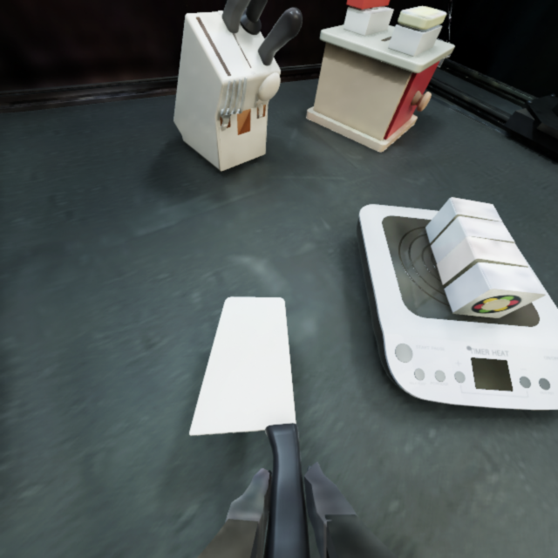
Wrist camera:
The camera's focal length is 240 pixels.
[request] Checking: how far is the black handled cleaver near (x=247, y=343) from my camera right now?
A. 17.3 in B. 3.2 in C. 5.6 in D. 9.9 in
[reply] C
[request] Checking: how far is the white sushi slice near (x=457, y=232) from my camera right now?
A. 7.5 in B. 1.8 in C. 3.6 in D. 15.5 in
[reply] A
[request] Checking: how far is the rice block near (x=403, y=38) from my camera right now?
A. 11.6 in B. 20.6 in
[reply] A
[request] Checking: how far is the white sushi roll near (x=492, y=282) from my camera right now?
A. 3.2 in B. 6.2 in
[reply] B
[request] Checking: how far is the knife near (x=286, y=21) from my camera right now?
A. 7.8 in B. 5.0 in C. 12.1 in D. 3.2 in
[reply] A
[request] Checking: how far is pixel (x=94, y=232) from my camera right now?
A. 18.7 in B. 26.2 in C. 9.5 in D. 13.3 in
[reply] C
